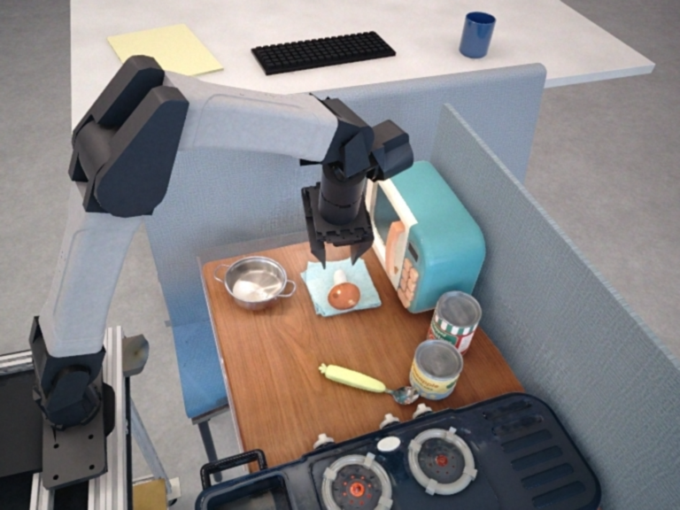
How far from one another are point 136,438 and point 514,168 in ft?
3.067

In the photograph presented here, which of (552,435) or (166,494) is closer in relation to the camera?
(552,435)

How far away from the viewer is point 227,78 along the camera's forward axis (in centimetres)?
129.9

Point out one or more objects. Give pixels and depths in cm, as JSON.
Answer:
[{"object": "blue mug", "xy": [474, 42], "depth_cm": 140.3}, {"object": "silver metal pot", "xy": [258, 275], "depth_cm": 90.4}, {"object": "keyboard", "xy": [348, 54], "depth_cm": 137.5}, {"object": "spoon", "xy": [330, 371], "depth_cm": 76.9}]

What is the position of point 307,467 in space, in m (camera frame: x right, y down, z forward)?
(-0.039, 0.255, 0.642)

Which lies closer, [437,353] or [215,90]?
[215,90]

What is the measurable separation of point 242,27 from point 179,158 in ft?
2.553

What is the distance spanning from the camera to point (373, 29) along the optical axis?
1533mm

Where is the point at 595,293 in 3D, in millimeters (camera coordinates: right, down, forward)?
(291, 44, 609)

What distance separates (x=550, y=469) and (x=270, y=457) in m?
0.349

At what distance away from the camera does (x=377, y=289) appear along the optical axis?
0.900m

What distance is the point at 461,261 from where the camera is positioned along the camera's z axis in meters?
0.779

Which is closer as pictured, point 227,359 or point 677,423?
point 677,423

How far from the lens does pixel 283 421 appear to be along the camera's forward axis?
2.391 feet

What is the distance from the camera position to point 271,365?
78.8 cm

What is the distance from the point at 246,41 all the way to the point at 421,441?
1174 millimetres

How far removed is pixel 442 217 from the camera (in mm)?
798

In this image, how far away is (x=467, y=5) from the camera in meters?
1.691
